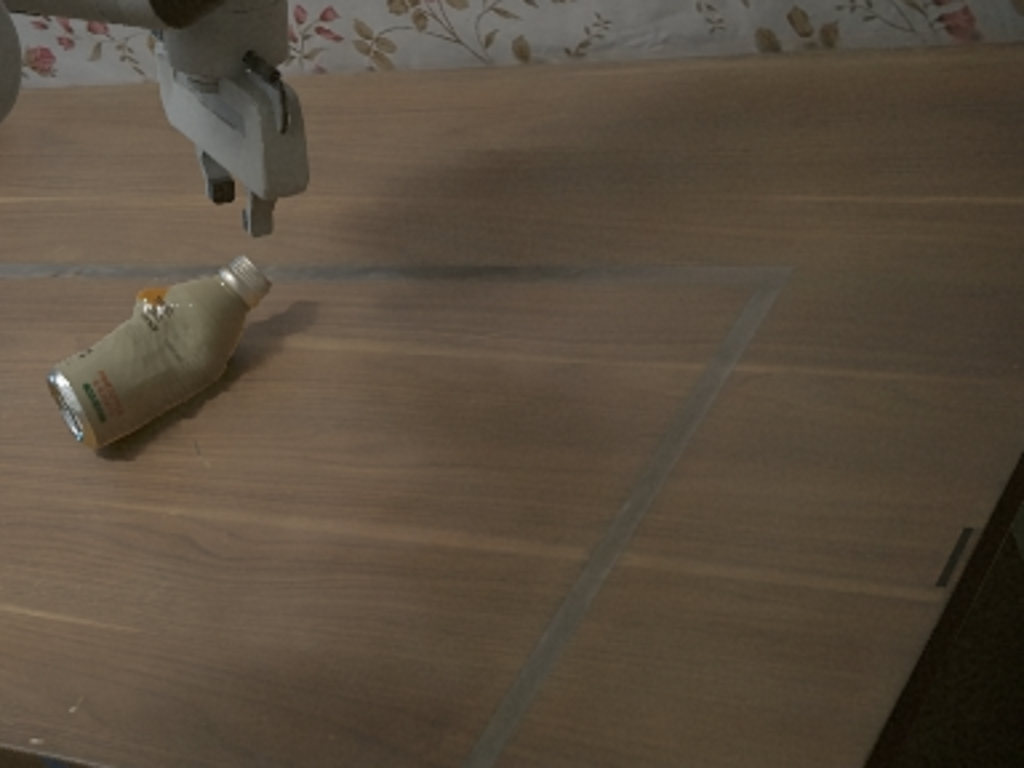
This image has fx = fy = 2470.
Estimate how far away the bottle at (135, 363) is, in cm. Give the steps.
Actual size ≈ 18.2 cm
Opposite edges: (61, 413), (265, 277)
Size in the image = √((265 - 61)² + (413 - 277)²) = 245 px
Distance from the camera = focal length × actual size / size in the image = 2470 × 18.2 / 245 = 183.5 cm
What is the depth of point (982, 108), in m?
1.688
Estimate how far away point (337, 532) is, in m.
1.625
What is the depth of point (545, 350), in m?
1.685
